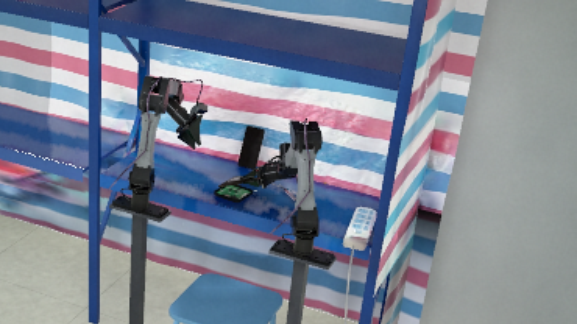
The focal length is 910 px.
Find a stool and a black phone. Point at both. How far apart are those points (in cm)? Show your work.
Stool: at (226, 310), depth ≈ 322.5 cm
Black phone: at (253, 151), depth ≈ 362.9 cm
Offset across the image ≈ 61.1 cm
Depth offset = 362.9 − 322.5 = 40.4 cm
Distance = √(offset across the image² + depth offset²) = √(61.1² + 40.4²) = 73.2 cm
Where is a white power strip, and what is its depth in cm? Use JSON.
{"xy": [356, 239], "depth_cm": 310.3}
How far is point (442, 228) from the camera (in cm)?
362.2
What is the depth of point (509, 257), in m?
3.543
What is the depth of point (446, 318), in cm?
377.5
